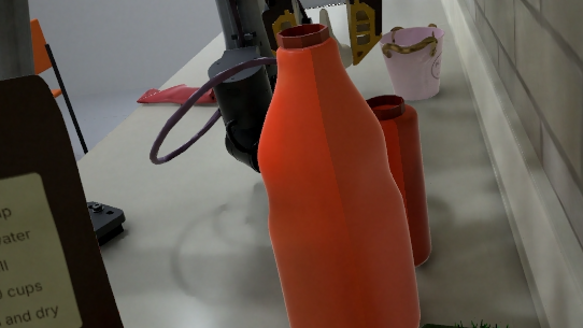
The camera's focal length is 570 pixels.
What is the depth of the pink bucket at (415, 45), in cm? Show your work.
True size ≈ 8.4 cm
Edges: (386, 65), (442, 60)
Size in pixels = √((442 - 386)² + (65 - 60)²) = 56 px
Depth = focal length × true size / size in pixels = 570 × 8.4 / 56 = 85.5 cm
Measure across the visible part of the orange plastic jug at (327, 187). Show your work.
True size ≈ 8.3 cm
Edges: (267, 198), (393, 177)
Size in pixels = √((393 - 267)² + (198 - 177)²) = 128 px
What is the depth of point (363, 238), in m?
0.348
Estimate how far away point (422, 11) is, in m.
1.392
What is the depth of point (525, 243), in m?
0.489
